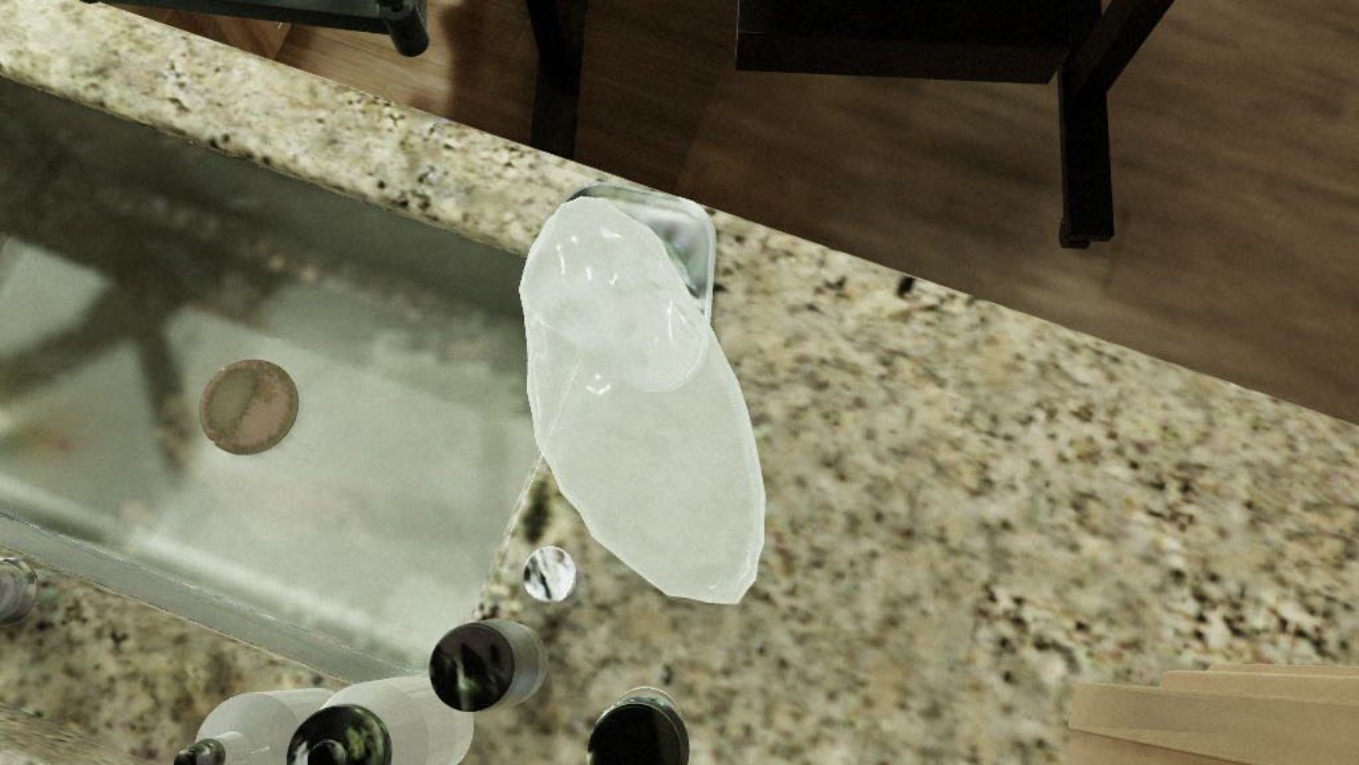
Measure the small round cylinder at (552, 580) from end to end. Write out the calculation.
Physical span: about 4.6 cm
Opposite edges: (537, 549), (562, 600)
Span in the image = sqrt((562 - 537)^2 + (600 - 549)^2) = 57 px
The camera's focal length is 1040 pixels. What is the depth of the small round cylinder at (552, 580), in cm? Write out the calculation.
Depth = focal length * physical span / span in the image = 1040 * 4.6 / 57 = 83.9 cm
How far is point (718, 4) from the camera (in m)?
2.07
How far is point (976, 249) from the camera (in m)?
1.94
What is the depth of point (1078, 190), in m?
1.85
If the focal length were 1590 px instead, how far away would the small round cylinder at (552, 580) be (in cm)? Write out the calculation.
Depth = focal length * physical span / span in the image = 1590 * 4.6 / 57 = 128.3 cm
